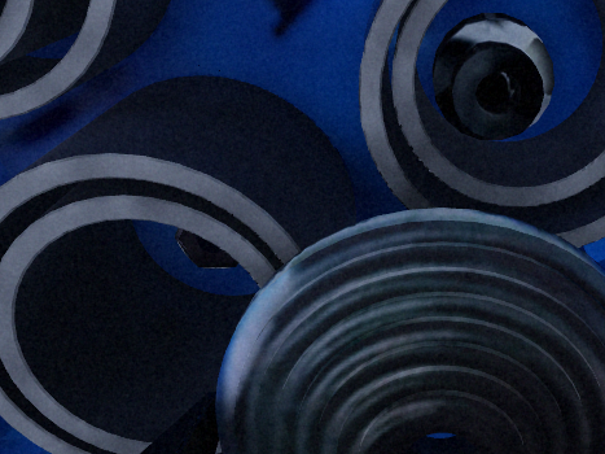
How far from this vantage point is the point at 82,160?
0.169 meters

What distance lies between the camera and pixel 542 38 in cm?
21.4

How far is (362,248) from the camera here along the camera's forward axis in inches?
5.17

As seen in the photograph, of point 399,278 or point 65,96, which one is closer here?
point 399,278

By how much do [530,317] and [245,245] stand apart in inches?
2.65

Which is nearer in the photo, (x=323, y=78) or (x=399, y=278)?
(x=399, y=278)

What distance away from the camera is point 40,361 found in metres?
0.195

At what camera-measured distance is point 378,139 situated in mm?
189

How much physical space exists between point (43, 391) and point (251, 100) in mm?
92

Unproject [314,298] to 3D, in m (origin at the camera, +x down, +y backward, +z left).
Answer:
(0.013, -0.135, -0.002)

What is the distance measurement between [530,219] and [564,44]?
0.176 feet

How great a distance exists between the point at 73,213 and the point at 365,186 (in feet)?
0.309

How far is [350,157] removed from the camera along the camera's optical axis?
234 millimetres

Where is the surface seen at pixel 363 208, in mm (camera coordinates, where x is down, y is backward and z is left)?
(-6, -240, -19)

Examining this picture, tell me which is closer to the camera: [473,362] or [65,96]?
[473,362]

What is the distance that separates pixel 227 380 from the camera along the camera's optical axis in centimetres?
14.6

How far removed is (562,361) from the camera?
12.9cm
